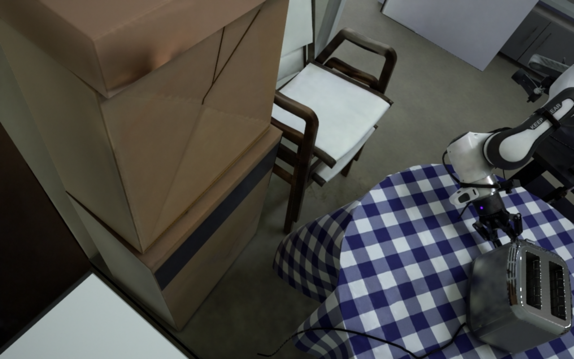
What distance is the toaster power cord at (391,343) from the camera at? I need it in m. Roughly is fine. 0.89
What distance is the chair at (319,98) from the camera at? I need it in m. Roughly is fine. 1.63
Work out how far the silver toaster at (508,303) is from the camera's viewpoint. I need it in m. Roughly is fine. 0.87
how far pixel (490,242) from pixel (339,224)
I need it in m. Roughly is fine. 0.46
